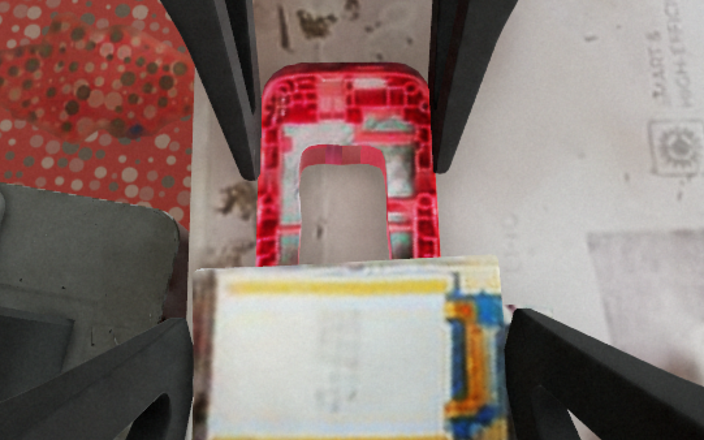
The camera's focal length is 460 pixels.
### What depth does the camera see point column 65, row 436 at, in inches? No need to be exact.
2 inches

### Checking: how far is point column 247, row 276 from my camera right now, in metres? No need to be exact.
0.09 metres

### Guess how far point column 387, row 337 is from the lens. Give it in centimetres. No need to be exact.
9 centimetres

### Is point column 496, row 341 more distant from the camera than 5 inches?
nope

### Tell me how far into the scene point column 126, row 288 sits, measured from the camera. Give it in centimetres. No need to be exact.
67 centimetres

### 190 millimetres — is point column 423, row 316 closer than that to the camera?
yep

